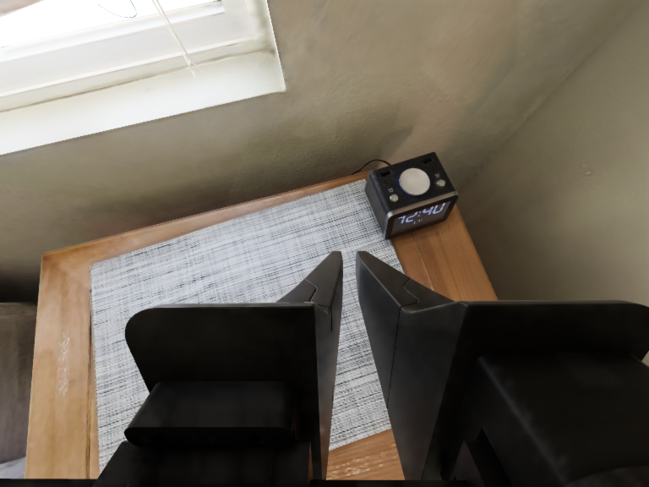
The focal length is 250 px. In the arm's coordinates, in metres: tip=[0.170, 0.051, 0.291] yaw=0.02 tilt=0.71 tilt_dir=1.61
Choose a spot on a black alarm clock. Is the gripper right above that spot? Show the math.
Black alarm clock: pixel (403, 191)
Where the gripper would land: (339, 299)
Error right in the image ≈ 0.085 m
Error up in the image ≈ 0.131 m
Image right, in the arm's axes = (cos(yaw), sin(yaw)) = (cos(0.02), sin(0.02)) = (1.000, 0.020)
Image up, in the arm's axes = (-sin(yaw), cos(yaw)) = (-0.020, 1.000)
Move = error right × image right + error up × image up = 0.085 × (1.000, 0.020) + 0.131 × (-0.020, 1.000) = (0.082, 0.133) m
New position = tip + move = (0.170, 0.051) + (0.082, 0.133) = (0.252, 0.184) m
Length of the move = √(0.082² + 0.133²) = 0.156 m
Lined up (within 0.02 m)? 0.156 ≥ 0.02, so no
